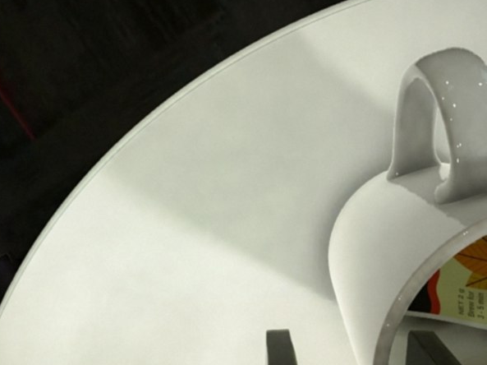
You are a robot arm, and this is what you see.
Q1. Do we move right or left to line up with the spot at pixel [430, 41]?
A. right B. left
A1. A.

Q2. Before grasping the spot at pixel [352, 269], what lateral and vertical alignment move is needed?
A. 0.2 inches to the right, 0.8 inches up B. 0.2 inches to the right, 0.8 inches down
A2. A.

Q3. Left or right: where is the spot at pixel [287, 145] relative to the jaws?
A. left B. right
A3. A.

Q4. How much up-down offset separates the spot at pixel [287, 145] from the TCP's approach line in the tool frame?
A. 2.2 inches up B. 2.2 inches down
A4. A.

